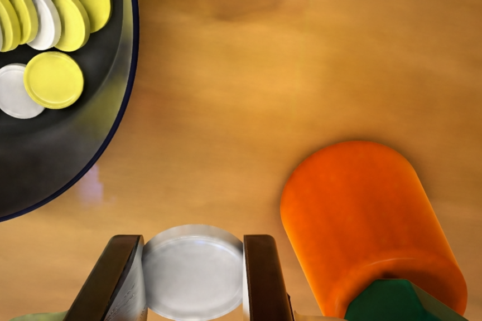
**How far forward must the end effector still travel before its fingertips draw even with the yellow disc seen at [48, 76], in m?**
About 0.126 metres

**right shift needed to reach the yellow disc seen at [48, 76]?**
No

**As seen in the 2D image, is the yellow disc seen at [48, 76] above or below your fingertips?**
Above

